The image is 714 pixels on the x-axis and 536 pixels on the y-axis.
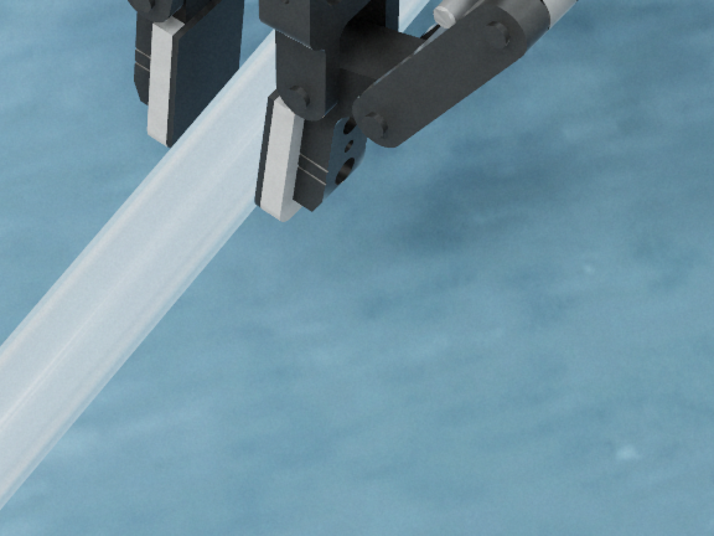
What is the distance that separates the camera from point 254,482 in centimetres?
69.7

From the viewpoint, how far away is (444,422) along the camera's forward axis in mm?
700

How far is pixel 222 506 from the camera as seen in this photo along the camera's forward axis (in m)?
0.695

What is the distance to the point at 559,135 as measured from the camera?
0.729 m

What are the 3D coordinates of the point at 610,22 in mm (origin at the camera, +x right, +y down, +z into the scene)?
(57, -55, 741)

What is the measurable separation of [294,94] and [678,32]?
13.1 cm

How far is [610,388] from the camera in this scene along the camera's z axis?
70.1 cm

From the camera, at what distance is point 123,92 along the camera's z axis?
74.1 centimetres

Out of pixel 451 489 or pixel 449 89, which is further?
pixel 451 489

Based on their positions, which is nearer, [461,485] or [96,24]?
[461,485]

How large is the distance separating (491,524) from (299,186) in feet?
0.270

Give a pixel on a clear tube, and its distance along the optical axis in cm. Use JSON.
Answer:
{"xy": [41, 375], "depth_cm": 65.2}

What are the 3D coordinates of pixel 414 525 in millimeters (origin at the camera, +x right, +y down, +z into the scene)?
(12, 54, 690)

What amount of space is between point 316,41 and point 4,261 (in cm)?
13.0

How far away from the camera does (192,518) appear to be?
2.277ft

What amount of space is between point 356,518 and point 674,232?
0.310 ft

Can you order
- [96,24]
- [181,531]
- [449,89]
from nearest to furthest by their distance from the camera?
1. [449,89]
2. [181,531]
3. [96,24]

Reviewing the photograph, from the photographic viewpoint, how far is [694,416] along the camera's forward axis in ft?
2.286
